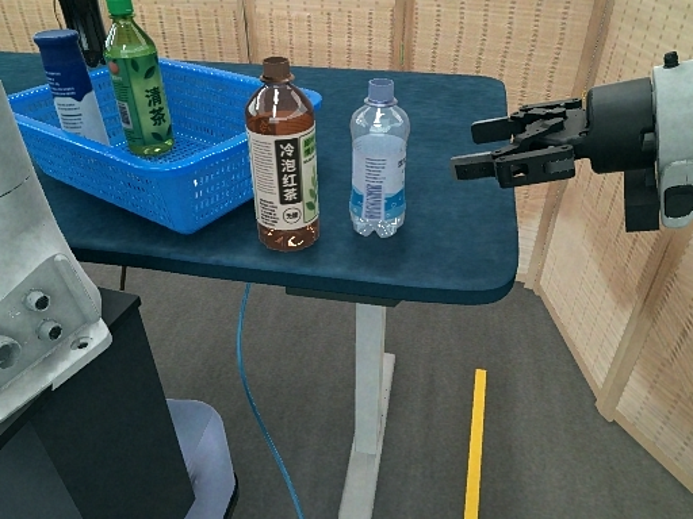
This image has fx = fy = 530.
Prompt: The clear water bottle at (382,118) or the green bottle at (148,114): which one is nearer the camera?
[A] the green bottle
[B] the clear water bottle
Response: B

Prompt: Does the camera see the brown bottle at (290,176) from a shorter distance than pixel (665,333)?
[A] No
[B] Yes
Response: B

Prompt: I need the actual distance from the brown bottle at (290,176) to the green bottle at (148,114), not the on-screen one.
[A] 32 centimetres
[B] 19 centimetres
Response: A

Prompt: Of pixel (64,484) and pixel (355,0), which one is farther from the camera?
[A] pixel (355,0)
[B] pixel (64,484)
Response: A

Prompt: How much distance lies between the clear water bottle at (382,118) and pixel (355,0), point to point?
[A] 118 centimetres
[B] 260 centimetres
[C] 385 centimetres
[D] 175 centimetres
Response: A

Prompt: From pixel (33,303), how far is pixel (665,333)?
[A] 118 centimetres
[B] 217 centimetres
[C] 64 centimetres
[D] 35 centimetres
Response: A

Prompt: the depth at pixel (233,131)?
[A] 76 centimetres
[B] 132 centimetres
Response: A

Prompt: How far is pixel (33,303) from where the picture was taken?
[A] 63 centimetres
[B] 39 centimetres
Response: B

